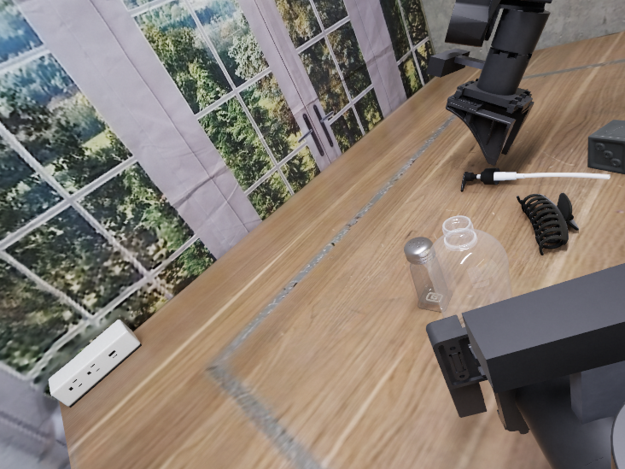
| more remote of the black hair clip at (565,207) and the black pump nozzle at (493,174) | The black pump nozzle. |
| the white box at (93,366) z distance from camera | 23.5 in. |
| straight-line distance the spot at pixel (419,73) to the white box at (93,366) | 50.3 in. |
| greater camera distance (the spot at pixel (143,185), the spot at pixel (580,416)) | The spot at pixel (143,185). |
